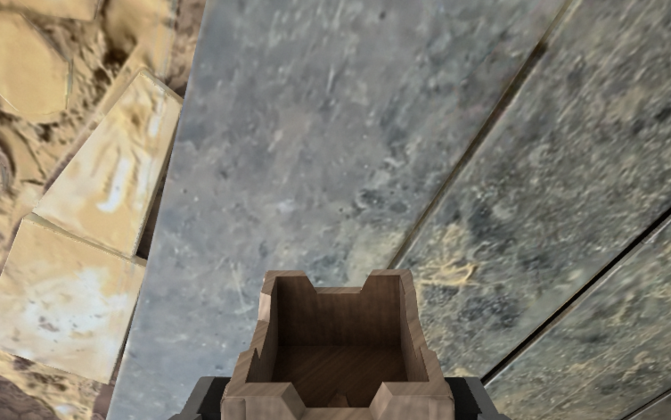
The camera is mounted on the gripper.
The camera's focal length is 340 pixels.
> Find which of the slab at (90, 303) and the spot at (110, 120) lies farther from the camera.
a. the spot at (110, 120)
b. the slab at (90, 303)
b
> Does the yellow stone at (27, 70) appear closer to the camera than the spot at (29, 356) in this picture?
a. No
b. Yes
b
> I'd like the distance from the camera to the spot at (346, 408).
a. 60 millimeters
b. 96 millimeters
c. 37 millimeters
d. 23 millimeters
b
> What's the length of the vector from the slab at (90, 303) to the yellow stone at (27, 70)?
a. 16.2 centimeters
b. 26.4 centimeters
b
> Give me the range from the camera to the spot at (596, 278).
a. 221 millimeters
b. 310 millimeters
b
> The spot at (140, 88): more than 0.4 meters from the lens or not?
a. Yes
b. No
b
